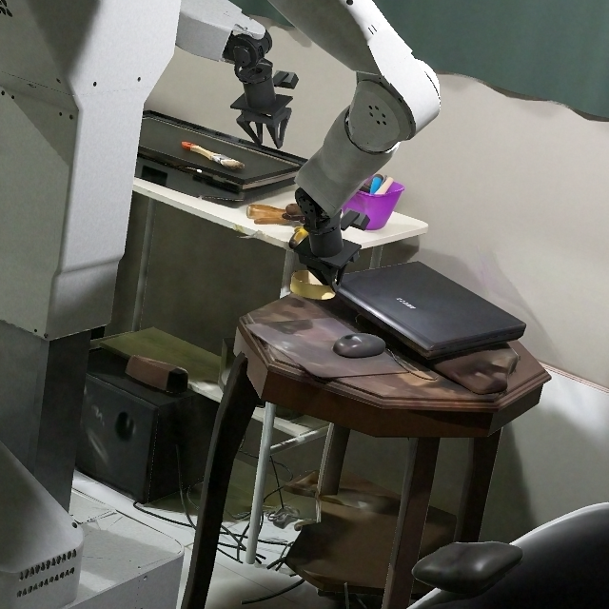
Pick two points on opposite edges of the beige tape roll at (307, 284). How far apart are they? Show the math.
Real size ≈ 7.4 cm
Endpoints: (291, 280), (331, 288)
Size in pixels = √((331 - 291)² + (288 - 280)²) = 41 px
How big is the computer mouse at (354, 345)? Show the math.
Real size ≈ 9.7 cm
Endpoints: (333, 345), (385, 345)
Size in pixels = 385 - 333 = 52 px
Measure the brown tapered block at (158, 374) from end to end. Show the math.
Real size ≈ 14.4 cm
Endpoints: (127, 364), (188, 384)
Size in pixels = √((188 - 127)² + (384 - 364)²) = 64 px
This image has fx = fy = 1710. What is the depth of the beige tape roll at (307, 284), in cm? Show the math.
Distance = focal length × real size / size in pixels = 1710 × 7.4 / 41 = 308.6 cm
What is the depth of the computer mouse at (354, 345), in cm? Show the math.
Distance = focal length × real size / size in pixels = 1710 × 9.7 / 52 = 319.0 cm
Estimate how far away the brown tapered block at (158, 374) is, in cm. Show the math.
Distance = focal length × real size / size in pixels = 1710 × 14.4 / 64 = 384.8 cm
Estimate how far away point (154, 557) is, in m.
2.980
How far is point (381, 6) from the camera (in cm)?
352.6
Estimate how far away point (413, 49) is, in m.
3.514
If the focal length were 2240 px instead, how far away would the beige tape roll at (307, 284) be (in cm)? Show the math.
Distance = focal length × real size / size in pixels = 2240 × 7.4 / 41 = 404.3 cm
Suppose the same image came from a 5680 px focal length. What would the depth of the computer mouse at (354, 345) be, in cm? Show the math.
Distance = focal length × real size / size in pixels = 5680 × 9.7 / 52 = 1059.5 cm
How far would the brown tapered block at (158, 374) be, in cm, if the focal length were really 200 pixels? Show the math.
Distance = focal length × real size / size in pixels = 200 × 14.4 / 64 = 45.0 cm
